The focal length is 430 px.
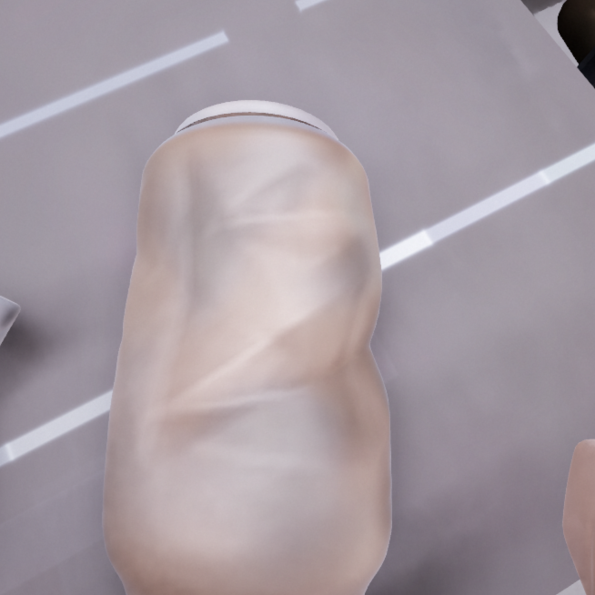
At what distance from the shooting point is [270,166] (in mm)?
98

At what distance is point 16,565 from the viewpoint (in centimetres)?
13.2

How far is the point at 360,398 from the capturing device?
0.100 m

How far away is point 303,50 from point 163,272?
13.0 cm

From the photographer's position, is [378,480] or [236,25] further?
[236,25]

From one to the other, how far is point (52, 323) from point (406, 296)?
5.00 inches

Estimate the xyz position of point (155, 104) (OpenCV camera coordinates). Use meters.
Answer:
(-0.058, -0.079, 0.173)

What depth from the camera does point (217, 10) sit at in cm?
18.5

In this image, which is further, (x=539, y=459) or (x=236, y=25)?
(x=236, y=25)

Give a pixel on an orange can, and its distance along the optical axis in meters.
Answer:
(241, 416), 0.085 meters

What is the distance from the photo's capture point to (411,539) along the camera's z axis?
0.137 metres

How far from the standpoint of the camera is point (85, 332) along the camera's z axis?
150 mm

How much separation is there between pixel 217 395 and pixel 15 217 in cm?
12.7

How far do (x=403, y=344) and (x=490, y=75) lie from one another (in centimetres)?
12.1

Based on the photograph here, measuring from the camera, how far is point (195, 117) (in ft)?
0.364

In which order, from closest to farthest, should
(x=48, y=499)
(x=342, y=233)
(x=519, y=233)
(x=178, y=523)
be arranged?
(x=178, y=523), (x=342, y=233), (x=48, y=499), (x=519, y=233)

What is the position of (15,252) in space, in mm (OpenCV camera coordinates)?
(-105, -17, 156)

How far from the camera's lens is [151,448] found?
0.085m
